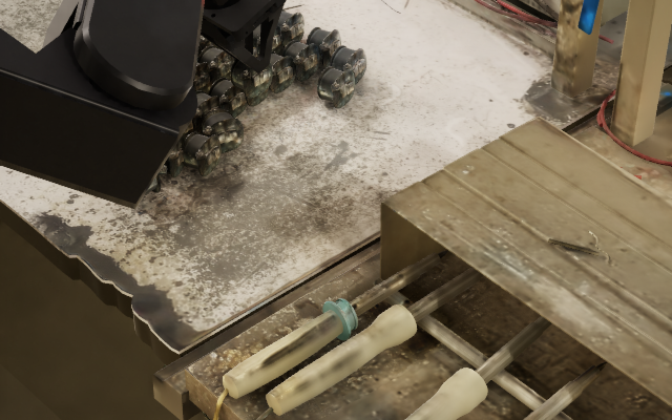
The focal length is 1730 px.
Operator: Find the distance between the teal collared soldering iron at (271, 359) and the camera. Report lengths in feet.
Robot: 4.2 ft
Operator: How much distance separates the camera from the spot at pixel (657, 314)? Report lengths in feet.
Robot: 4.0 ft
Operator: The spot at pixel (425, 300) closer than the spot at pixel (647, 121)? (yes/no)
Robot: yes
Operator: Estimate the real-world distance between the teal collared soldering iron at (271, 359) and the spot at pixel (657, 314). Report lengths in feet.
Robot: 0.9 ft
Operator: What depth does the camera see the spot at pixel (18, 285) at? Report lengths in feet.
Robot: 9.1 ft
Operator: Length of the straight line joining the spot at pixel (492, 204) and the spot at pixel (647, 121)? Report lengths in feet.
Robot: 0.9 ft
